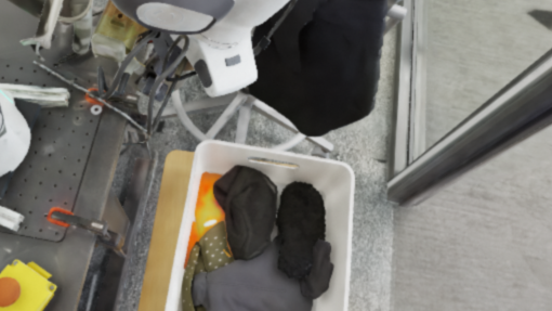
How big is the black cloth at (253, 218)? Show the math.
Actual size ≈ 17.3 cm
Edge pixels: (237, 164), (263, 252)
Size in the image = √((263 − 237)² + (252 − 164)²) = 92 px
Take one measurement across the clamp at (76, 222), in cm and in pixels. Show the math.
Actual size ≈ 14.3 cm
Edge pixels: (51, 210), (122, 245)
Size in the image = √((122 − 51)² + (245 − 210)²) = 79 px
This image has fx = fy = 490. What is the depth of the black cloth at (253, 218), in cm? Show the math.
Depth = focal length × actual size ÷ size in the image = 490 × 17.3 ÷ 92 = 92.1 cm
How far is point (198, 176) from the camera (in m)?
0.94
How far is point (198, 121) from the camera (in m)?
1.82
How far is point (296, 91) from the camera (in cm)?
91.0
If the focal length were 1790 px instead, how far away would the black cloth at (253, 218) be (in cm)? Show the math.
Depth = focal length × actual size ÷ size in the image = 1790 × 17.3 ÷ 92 = 336.6 cm
